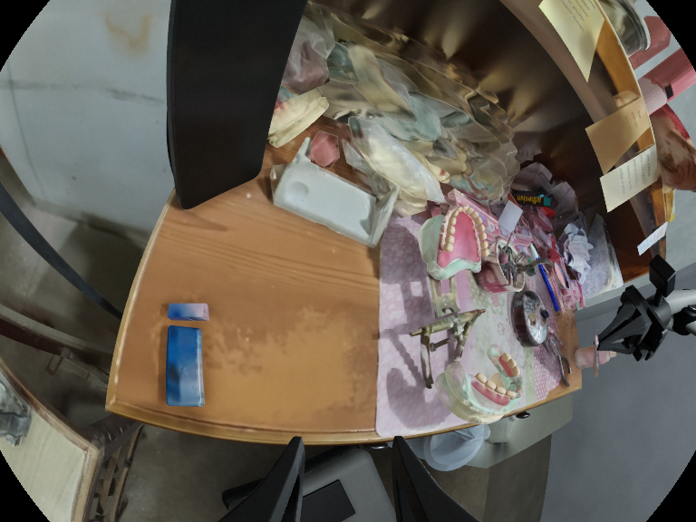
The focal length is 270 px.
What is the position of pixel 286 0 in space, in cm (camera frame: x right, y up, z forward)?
(-3.3, 13.9, 9.6)

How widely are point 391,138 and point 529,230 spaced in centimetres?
33.1

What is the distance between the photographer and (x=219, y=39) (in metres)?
0.093

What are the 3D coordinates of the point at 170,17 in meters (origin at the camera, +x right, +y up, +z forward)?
(-0.079, 0.108, 0.068)

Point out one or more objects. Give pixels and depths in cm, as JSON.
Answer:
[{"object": "white rectangular tray", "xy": [303, 179], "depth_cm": 22.9}, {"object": "black phone", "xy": [225, 132], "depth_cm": 15.2}, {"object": "dental articulator", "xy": [504, 396], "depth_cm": 16.3}, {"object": "blue rectangular block", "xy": [179, 363], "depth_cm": 13.7}]

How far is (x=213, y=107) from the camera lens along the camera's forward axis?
12.8cm

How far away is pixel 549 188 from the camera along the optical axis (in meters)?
0.421

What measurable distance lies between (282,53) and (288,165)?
0.107 metres

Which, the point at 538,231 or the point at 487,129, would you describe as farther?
the point at 538,231

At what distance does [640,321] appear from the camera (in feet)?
0.669

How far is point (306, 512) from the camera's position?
1.715 ft

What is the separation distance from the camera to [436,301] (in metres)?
0.229

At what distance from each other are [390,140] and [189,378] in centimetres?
26.1

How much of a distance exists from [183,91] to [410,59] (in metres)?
0.285

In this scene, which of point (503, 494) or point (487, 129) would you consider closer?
point (487, 129)

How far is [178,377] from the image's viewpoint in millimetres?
133

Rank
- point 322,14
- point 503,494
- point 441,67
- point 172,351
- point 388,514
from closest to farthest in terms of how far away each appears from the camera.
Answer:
point 172,351 < point 322,14 < point 441,67 < point 388,514 < point 503,494

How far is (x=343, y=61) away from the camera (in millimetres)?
207
